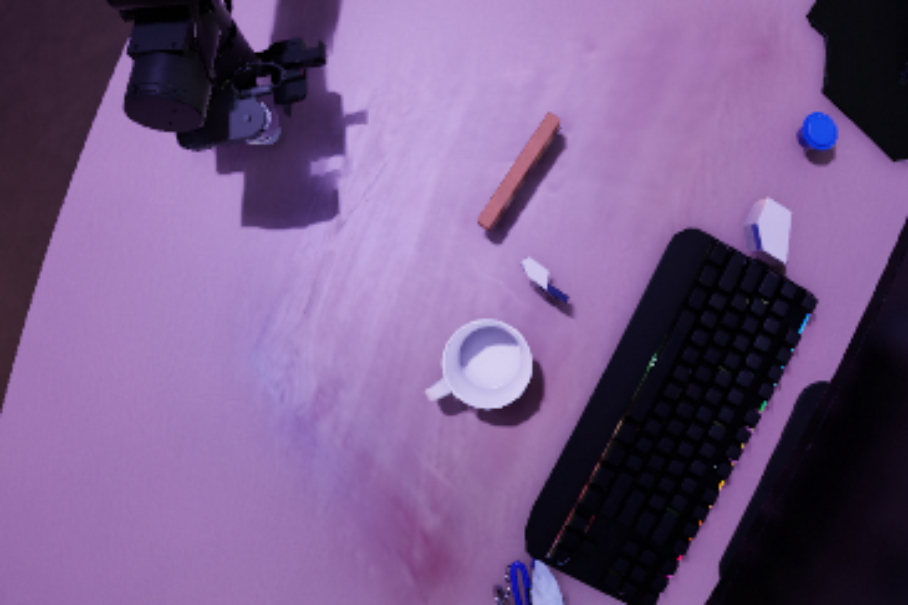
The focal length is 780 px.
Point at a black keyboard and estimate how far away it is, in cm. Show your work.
Location: (643, 464)
Edge pixels: (584, 582), (751, 259)
Size in the image = sqrt((751 - 584)^2 + (582 - 259)^2) = 364 px
Physical size ≈ 35.5 cm
Depth = focal length * physical size / size in the image = 780 * 35.5 / 364 = 76.1 cm
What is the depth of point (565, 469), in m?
0.74
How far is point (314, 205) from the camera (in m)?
0.75
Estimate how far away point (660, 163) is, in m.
0.72
